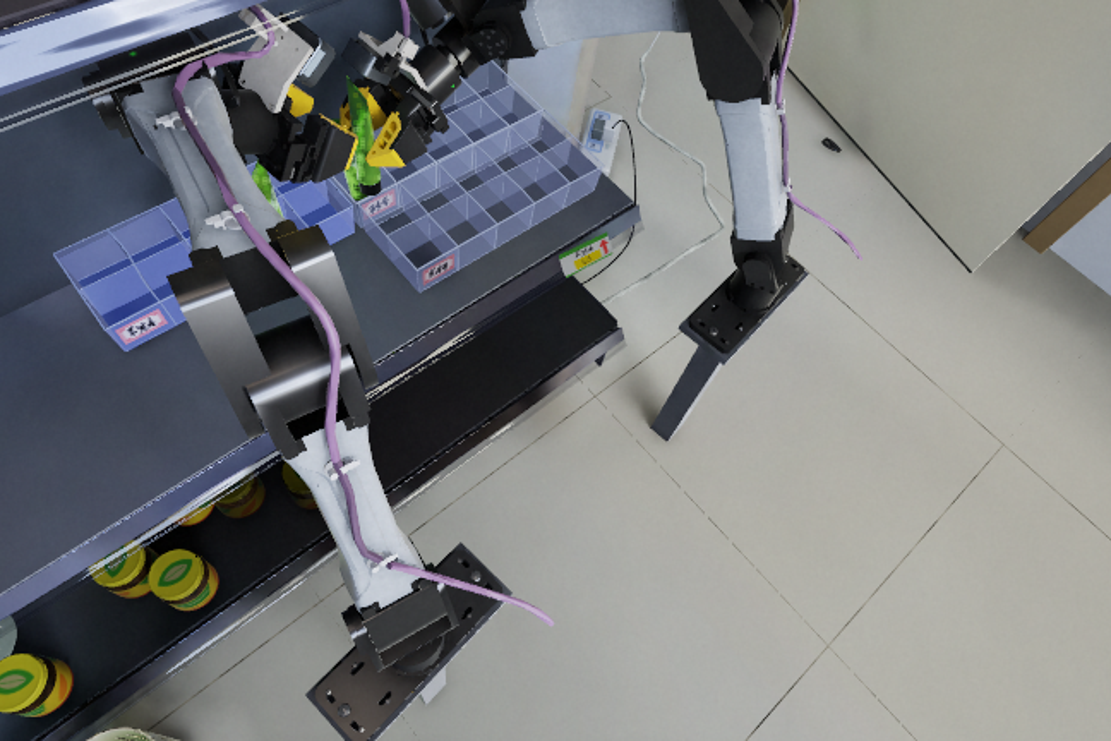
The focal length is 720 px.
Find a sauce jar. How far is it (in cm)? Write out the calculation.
Position in the image: (18, 676)
Edges: (28, 653), (28, 716)
Size in pixels = 716 - 653 = 63 px
Actual size: about 7.5 cm
Distance = focal length * actual size / size in pixels = 720 * 7.5 / 63 = 85.7 cm
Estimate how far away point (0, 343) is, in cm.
83.4
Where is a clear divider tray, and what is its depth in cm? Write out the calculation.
Position in the image: (420, 223)
Edges: (458, 152), (509, 239)
Size in pixels = sqrt((509 - 458)^2 + (239 - 152)^2) = 101 px
Actual size: about 14.1 cm
Distance = focal length * actual size / size in pixels = 720 * 14.1 / 101 = 100.5 cm
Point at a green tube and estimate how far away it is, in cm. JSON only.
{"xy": [371, 179], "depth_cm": 85.1}
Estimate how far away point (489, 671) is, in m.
1.150
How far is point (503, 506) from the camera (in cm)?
128.2
